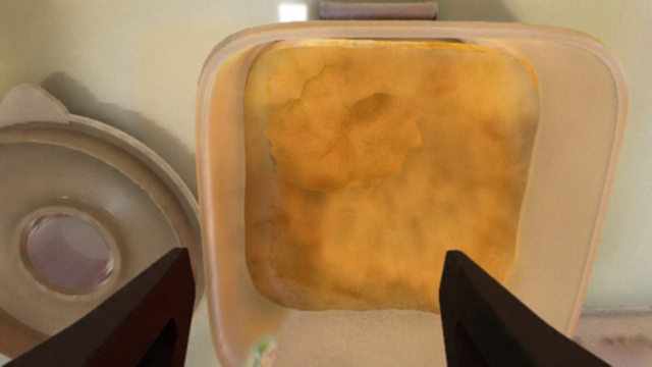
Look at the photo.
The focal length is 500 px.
**Question:** How far would my fingertips travel in a straight line to get to point 148,203, in metres? Answer in a sentence.
**Answer:** Point 148,203 is 0.157 meters away.

**Question:** Find the distance between point 327,58 and the camera. [metres] Answer in a sentence.
**Answer:** It's 0.153 meters away.

**Question:** Tell me the along-axis distance from the gripper's tips to point 373,290. [metres] Tell me briefly.
**Answer:** 0.048 meters from the fingertips.

**Question:** How far sideways must you move the gripper to be aligned with point 327,58, in metres? Tell me briefly.
**Answer:** 0.002 meters to the right or so.

**Question:** how far is point 373,290 off the gripper centerline, left or right, in metres? Answer in a sentence.
**Answer:** It comes to 0.019 meters to the right.

